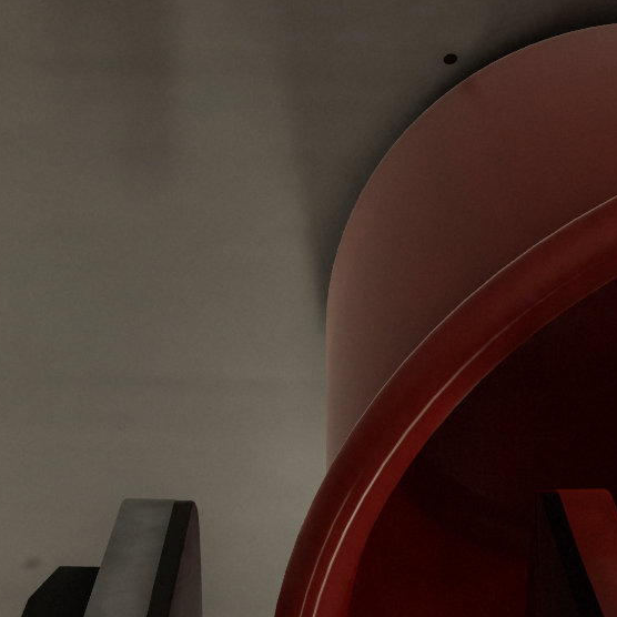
Prompt: Tell me the distance between the camera and the surface at (16, 212).
A. 15.8 cm
B. 9.3 cm
Response: A. 15.8 cm

Prompt: Distance of the surface at (315, 398) from the lens?
A. 16.8 cm
B. 25.9 cm
Response: A. 16.8 cm

Prompt: Can you tell how far the surface at (346, 602) is from the camera?
A. 8.9 cm
B. 36.1 cm
C. 17.9 cm
Response: A. 8.9 cm

